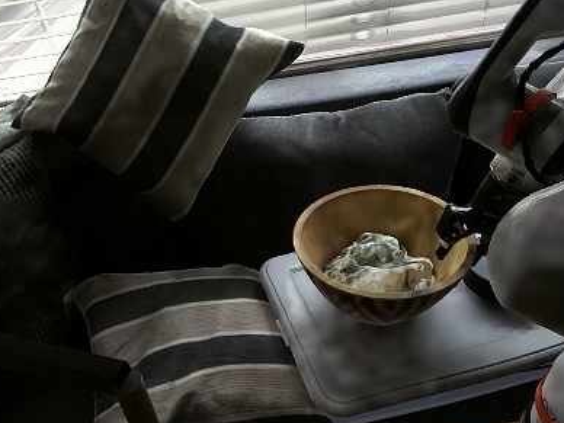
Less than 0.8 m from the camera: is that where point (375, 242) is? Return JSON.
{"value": false}
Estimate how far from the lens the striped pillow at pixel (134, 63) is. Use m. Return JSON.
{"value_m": 1.061}
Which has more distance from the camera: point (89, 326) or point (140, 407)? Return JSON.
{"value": "point (89, 326)"}
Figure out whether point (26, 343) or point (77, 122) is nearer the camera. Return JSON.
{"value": "point (26, 343)"}
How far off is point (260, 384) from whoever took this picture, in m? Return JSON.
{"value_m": 0.984}
